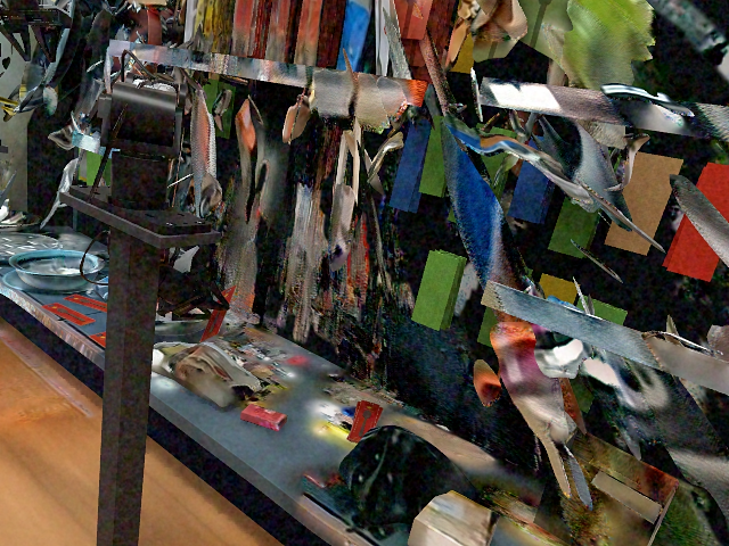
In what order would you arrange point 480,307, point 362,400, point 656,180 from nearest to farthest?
point 656,180
point 480,307
point 362,400

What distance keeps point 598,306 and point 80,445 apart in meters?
1.070

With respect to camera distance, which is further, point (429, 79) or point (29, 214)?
point (29, 214)

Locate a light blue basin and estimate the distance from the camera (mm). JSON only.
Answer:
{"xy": [59, 269], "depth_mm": 1426}

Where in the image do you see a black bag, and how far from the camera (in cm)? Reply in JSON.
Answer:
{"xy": [383, 457], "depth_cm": 77.0}

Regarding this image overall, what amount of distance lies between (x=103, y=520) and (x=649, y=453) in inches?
36.16

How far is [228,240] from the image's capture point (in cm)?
137.4

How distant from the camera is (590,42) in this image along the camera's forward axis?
60.4 centimetres

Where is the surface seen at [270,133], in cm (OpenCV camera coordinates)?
(-24.7, -36.7, 122.9)

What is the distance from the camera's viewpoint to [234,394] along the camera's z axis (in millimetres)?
955

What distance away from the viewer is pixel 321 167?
1155mm

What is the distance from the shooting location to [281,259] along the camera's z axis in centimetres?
126.9

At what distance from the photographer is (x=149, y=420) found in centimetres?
107.2

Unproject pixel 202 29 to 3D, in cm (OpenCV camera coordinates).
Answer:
(-35.9, -54.1, 103.5)

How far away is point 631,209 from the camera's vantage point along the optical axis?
71.6cm

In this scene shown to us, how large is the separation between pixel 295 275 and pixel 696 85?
926 millimetres

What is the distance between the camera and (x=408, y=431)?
0.822m

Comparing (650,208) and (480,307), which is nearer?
(650,208)

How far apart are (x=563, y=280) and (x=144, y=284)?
0.696 meters
